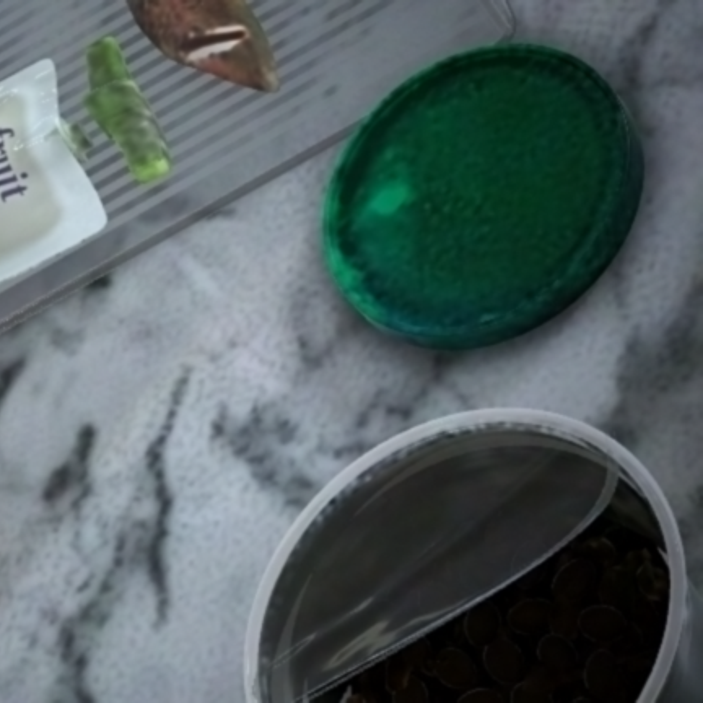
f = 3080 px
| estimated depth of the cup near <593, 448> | 64.5 cm. |
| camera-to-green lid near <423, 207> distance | 84.5 cm. |
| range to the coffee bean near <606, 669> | 64.4 cm. |
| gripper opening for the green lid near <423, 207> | 9.1 cm. |
